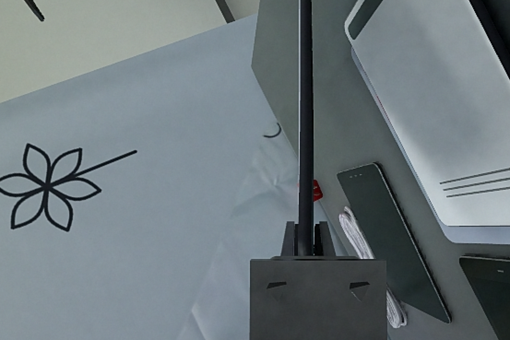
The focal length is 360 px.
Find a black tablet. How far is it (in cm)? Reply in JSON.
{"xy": [386, 242], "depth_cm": 46.7}
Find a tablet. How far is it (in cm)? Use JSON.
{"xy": [306, 55], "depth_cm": 17.2}
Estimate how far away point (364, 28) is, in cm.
29.2
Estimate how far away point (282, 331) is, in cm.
7.1
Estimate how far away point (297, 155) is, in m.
0.686
